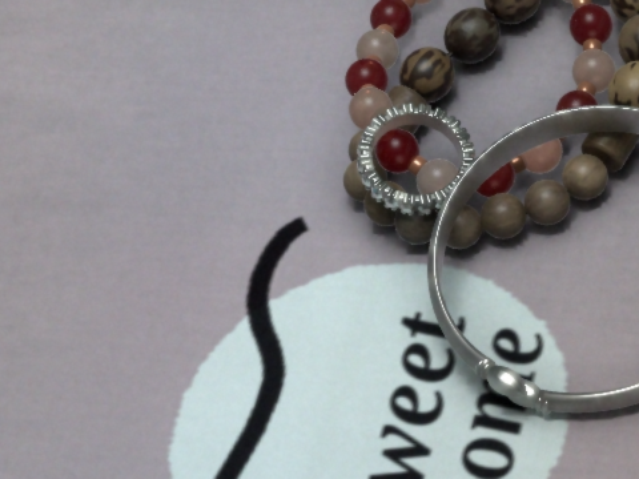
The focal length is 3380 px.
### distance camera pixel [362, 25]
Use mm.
652

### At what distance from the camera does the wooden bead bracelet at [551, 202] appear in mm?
602

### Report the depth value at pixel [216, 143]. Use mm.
642

